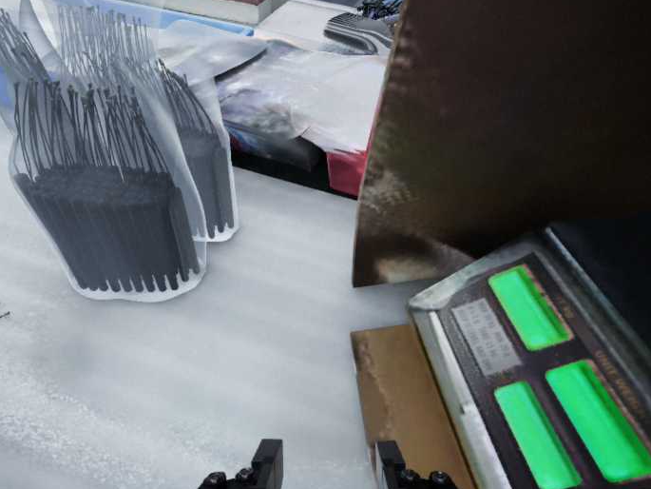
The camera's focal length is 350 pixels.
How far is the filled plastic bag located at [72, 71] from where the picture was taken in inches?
~8.3 inches
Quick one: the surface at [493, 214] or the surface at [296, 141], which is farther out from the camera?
The surface at [296, 141]
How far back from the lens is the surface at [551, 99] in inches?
~9.3 inches
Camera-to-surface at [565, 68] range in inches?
~8.7 inches
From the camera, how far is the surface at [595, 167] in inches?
~11.7 inches
